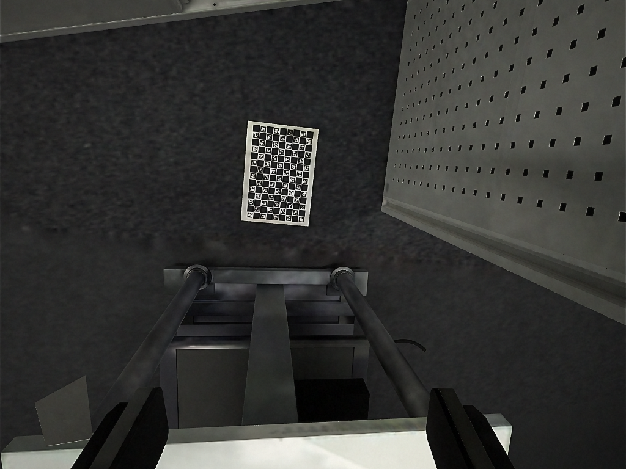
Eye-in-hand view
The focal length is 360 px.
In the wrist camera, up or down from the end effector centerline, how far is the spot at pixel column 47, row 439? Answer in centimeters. down 26.3
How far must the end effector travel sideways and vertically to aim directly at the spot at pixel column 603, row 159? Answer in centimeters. right 31.1, then up 3.0
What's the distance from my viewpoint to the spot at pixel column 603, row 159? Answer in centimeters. 38.3
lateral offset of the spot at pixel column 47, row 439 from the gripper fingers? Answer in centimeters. left 29.0
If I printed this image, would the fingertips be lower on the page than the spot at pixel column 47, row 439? no
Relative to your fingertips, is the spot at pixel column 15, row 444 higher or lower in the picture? lower
